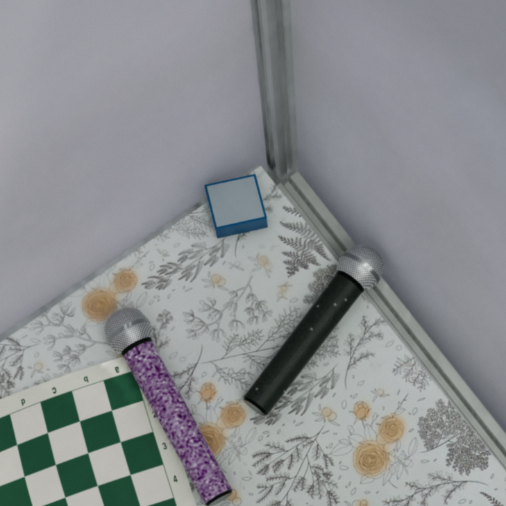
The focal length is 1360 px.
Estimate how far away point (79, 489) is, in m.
1.498
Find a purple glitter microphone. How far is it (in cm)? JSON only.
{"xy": [189, 437], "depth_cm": 148.3}
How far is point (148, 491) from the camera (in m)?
1.498
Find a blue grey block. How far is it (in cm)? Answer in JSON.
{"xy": [234, 216], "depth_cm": 158.0}
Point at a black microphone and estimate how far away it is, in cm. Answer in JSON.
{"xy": [351, 274], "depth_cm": 154.7}
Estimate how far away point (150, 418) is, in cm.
152.4
